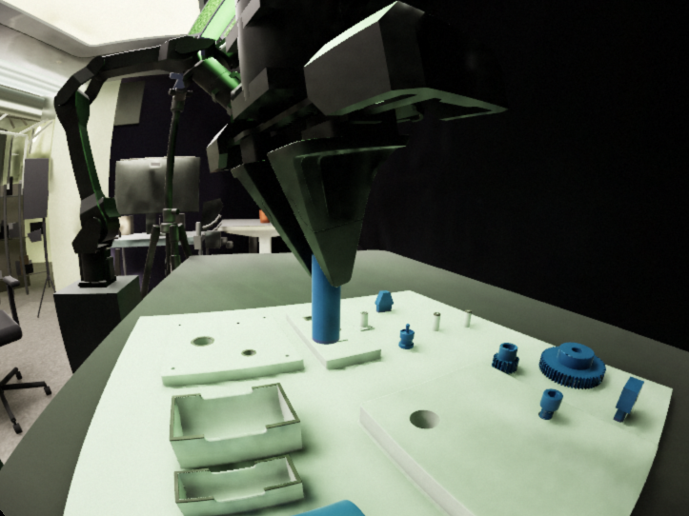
Find the depth of the large blue gear at 563,363.
roughly 0.185 m
Estimate how far the blue cylinder at 322,307 lies from the small blue block at 626,400 in the physical scene.
roughly 0.203 m
Check whether the distance from the camera to the light stand at 172,240 is below 0.46 m.
no
ok so the small blue block at 626,400 and the small blue gear at 508,355, which one is further away from the camera in this shot
the small blue gear
Which is the more faraway one, the chair at 15,284 or the blue cylinder at 322,307?
the chair
please estimate depth for the small blue bolt at 550,399
roughly 0.122 m
What is the distance between the camera and the spot at pixel 165,457?
roughly 0.111 m
Tell me how far into the scene the spot at pixel 608,332 sits, measured from the camera.
roughly 0.265 m
